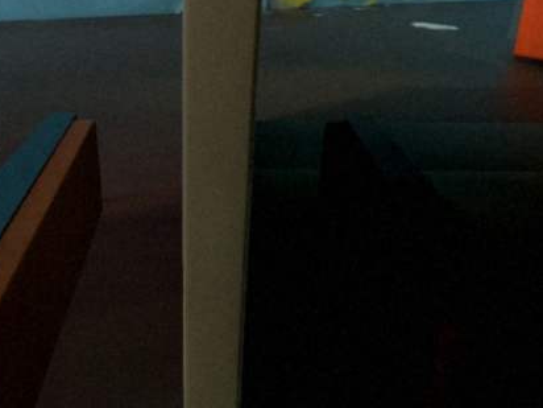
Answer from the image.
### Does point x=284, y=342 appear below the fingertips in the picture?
Yes.

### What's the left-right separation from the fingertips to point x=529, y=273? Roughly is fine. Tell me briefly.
From here, 7 centimeters to the right.

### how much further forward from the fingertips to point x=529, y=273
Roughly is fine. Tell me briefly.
Around 3 centimeters forward.

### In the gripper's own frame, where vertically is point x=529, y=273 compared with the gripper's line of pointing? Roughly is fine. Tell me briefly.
About 4 centimeters down.

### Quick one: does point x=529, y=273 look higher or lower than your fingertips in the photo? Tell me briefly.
In the photo, point x=529, y=273 appears lower than the fingertips.

